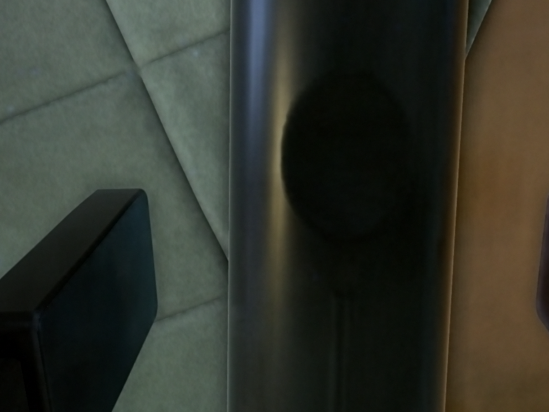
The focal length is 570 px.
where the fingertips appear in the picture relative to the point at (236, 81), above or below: Below.
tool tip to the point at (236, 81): 3 cm.
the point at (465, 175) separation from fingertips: 4 cm.
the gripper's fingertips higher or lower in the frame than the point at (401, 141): Lower.
